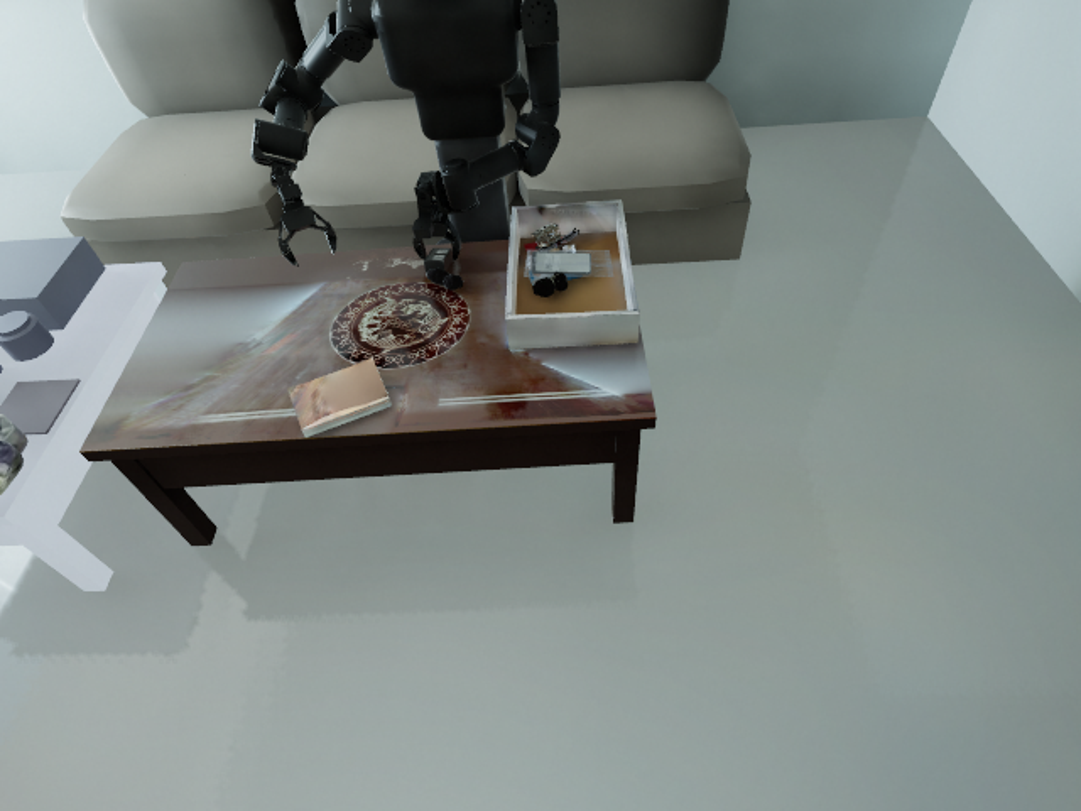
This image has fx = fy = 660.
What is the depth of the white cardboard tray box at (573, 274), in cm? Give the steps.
Actual size ≈ 32.8 cm
Opposite edges: (507, 278), (631, 271)
Apparent size = √((631 − 507)² + (278 − 271)²) = 124 px
Depth = focal length × actual size ÷ apparent size = 660 × 32.8 ÷ 124 = 174.6 cm
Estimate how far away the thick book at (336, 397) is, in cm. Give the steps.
Actual size ≈ 21.2 cm
Opposite edges: (295, 413), (381, 381)
Apparent size = √((381 − 295)² + (413 − 381)²) = 92 px
Depth = focal length × actual size ÷ apparent size = 660 × 21.2 ÷ 92 = 152.1 cm
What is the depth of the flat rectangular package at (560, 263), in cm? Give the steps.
Actual size ≈ 24.2 cm
Opposite edges: (525, 263), (611, 263)
Apparent size = 611 − 525 = 86 px
Depth = focal length × actual size ÷ apparent size = 660 × 24.2 ÷ 86 = 185.7 cm
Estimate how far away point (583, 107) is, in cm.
274.4
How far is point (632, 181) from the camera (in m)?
2.385
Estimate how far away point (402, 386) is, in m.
1.650
